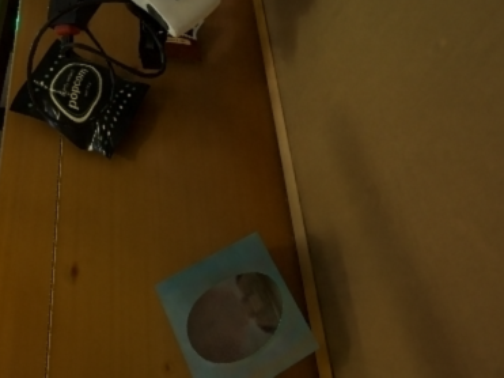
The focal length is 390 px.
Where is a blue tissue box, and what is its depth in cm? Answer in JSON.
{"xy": [257, 321], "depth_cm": 41.3}
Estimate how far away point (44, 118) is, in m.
0.533
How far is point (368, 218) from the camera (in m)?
0.333
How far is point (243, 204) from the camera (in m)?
0.530
